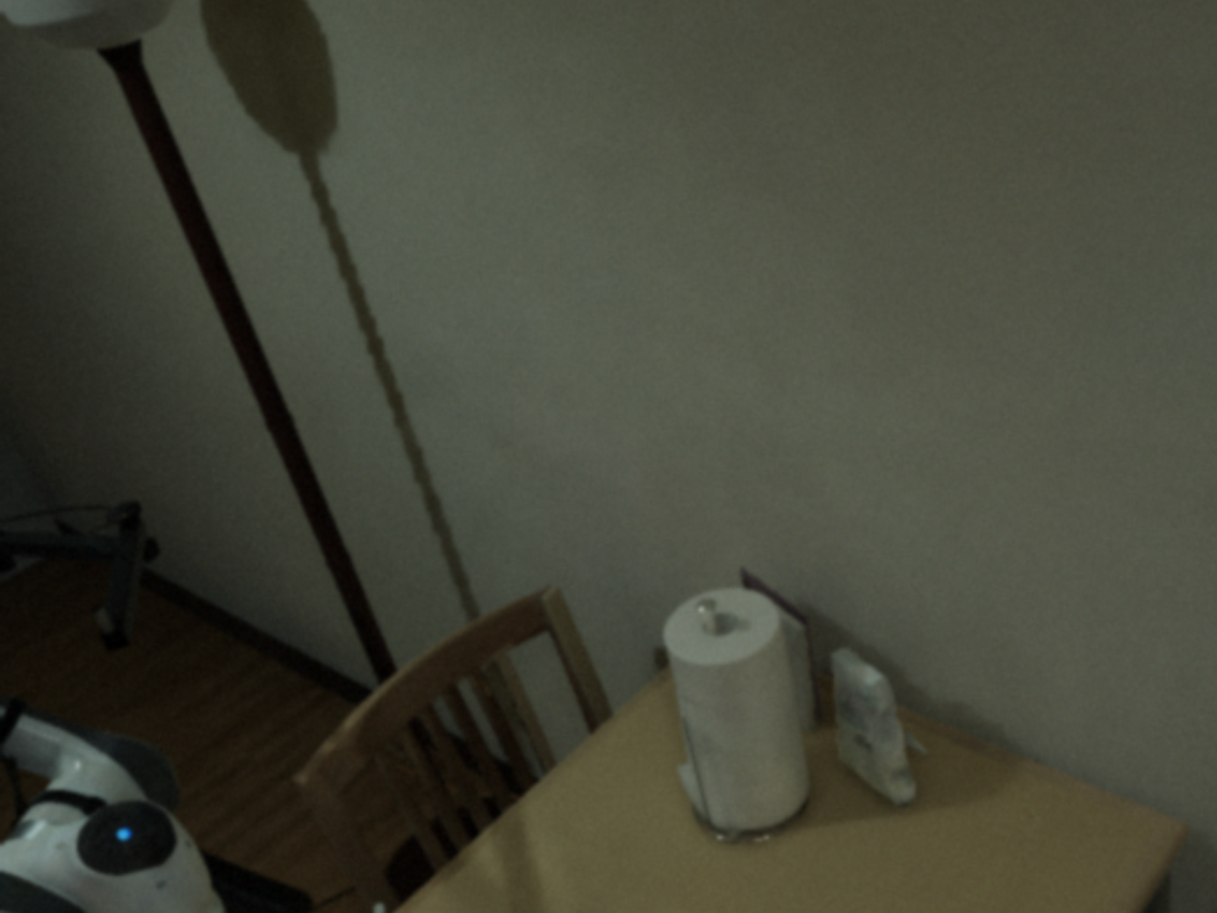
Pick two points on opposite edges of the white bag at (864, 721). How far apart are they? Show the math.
True size: about 20.8 cm
Endpoints: (831, 662), (910, 802)
Size in the image = sqrt((910 - 831)^2 + (802 - 662)^2) = 161 px
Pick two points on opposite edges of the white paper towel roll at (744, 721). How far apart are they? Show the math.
True size: about 30.8 cm
Endpoints: (712, 590), (771, 826)
Size in the image = sqrt((771 - 712)^2 + (826 - 590)^2) = 243 px
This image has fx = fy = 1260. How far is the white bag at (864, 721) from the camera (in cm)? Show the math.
Depth = focal length * true size / size in the image = 1260 * 20.8 / 161 = 162.8 cm
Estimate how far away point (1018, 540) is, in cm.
143.8
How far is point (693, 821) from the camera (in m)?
1.61
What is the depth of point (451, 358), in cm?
199.3
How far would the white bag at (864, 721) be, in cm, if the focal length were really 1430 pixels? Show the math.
Depth = focal length * true size / size in the image = 1430 * 20.8 / 161 = 184.7 cm
